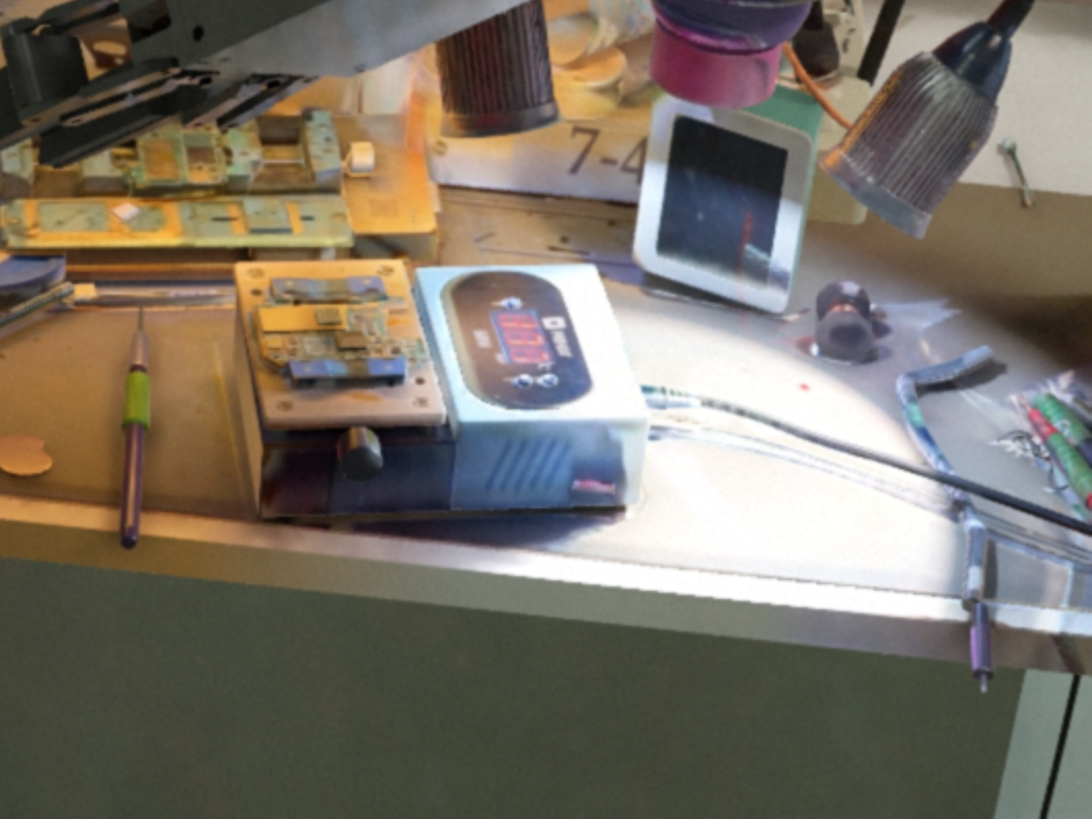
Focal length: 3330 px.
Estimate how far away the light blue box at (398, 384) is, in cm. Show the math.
True size ≈ 15.9 cm
Endpoints: (238, 390), (635, 376)
Size in pixels = √((635 - 238)² + (390 - 376)²) = 397 px
Depth = focal length × true size / size in pixels = 3330 × 15.9 / 397 = 133.4 cm
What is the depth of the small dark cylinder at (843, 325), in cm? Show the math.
True size ≈ 3.6 cm
Endpoints: (843, 282), (843, 361)
Size in pixels = 361 - 282 = 79 px
Depth = focal length × true size / size in pixels = 3330 × 3.6 / 79 = 151.7 cm
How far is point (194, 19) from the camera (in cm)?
105.6
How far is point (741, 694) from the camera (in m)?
2.018
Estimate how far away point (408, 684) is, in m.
2.032
